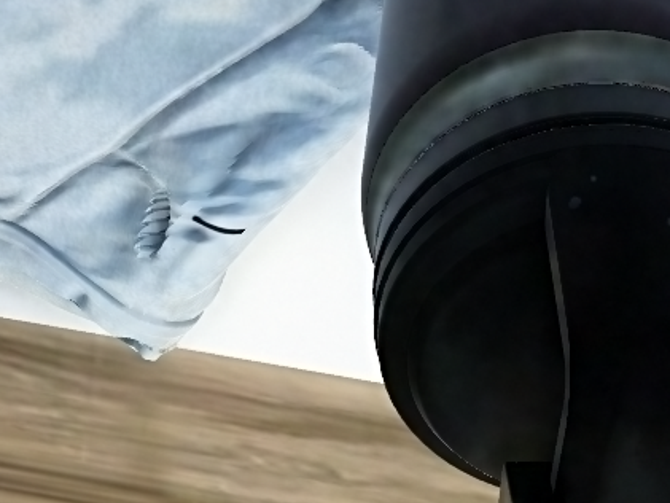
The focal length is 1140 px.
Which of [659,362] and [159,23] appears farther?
[159,23]

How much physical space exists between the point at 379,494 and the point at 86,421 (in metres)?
0.45

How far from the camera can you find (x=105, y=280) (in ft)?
1.61

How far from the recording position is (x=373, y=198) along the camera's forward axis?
0.22m

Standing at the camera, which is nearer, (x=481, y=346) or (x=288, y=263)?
(x=481, y=346)

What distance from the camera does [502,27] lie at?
201mm

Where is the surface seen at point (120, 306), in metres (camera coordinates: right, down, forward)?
(-0.092, 0.024, 0.495)

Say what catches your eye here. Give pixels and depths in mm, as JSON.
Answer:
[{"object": "dark bottle", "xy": [465, 24], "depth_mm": 209}]

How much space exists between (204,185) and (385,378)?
267 millimetres

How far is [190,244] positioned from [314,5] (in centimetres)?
10.7

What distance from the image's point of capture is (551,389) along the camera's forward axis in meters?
0.18

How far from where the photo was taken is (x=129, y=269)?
0.48 meters

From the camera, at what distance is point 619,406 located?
141 mm

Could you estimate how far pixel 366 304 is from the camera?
23.18 inches

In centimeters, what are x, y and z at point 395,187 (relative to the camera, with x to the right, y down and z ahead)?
(1.1, -1.1, 20.2)

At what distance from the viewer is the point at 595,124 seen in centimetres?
17.6

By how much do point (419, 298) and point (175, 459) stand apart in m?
1.59
